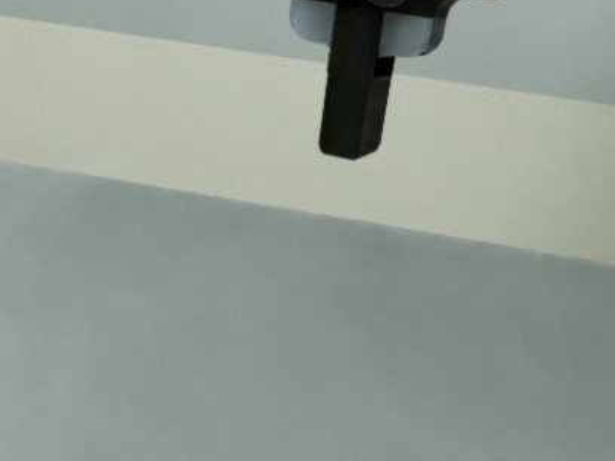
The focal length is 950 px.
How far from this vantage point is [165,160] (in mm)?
1564

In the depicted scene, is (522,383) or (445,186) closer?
(522,383)

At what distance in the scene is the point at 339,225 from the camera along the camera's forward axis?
0.218 m

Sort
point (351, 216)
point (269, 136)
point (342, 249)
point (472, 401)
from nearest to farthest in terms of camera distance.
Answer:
point (472, 401) < point (342, 249) < point (351, 216) < point (269, 136)

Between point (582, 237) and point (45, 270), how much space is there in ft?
4.372

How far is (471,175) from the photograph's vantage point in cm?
155.3

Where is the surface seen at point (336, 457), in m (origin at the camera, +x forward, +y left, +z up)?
(0.173, -0.005, -0.041)

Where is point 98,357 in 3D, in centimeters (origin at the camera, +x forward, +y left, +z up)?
(18.9, 4.1, -2.5)

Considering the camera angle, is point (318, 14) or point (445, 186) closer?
point (318, 14)

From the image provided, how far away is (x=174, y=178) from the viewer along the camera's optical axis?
1.531 metres

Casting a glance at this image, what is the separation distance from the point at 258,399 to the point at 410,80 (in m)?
1.611

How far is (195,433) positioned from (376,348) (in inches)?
1.58

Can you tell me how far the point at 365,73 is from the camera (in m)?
0.231

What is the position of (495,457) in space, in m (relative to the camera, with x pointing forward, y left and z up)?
(0.174, -0.034, -0.041)

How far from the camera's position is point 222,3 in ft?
6.360

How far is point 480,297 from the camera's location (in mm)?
203

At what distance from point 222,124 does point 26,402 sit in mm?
1478

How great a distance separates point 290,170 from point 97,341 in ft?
4.478

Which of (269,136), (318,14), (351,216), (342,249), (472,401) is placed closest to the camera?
(472,401)

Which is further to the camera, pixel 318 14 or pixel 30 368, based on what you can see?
pixel 318 14

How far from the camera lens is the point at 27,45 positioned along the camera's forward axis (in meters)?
1.807

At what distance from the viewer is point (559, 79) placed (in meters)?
1.764
